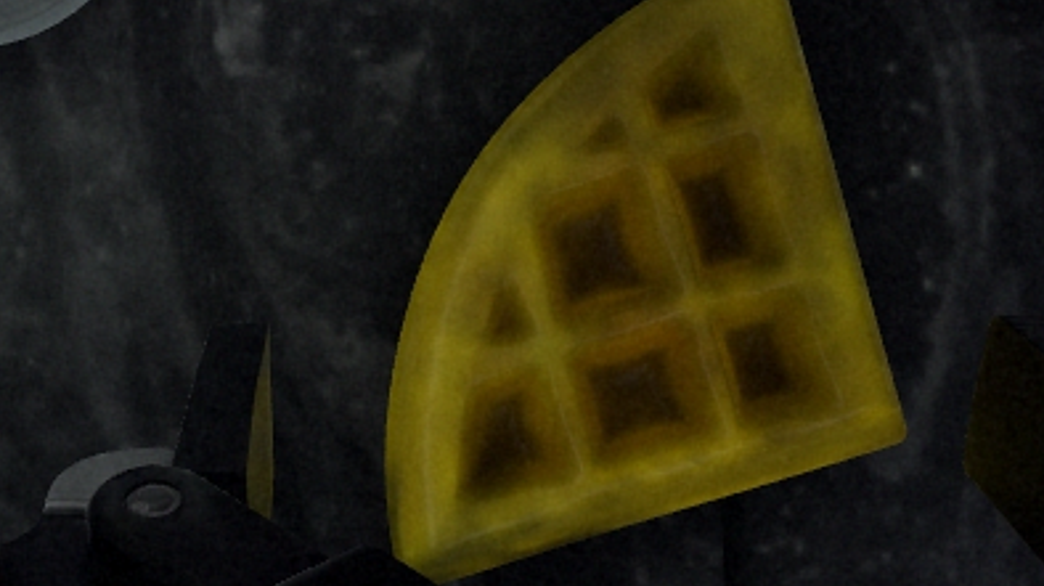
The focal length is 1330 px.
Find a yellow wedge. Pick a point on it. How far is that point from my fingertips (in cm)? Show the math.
Where the fingertips would meet: at (606, 341), depth ~ 17.5 cm
Yellow wedge: at (616, 367), depth ~ 20.6 cm
Ahead = object depth - fingertip depth = 20.6 - 17.5 = 3.1 cm
Right of the fingertips ~ 0.7 cm
Down from the fingertips ~ 0.5 cm
Distance = sqrt(ahead**2 + right**2 + down**2) = sqrt(3.1**2 + 0.7**2 + 0.5**2) = 3.2 cm
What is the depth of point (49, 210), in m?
0.238
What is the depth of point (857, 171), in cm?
23.7
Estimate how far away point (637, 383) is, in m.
0.207
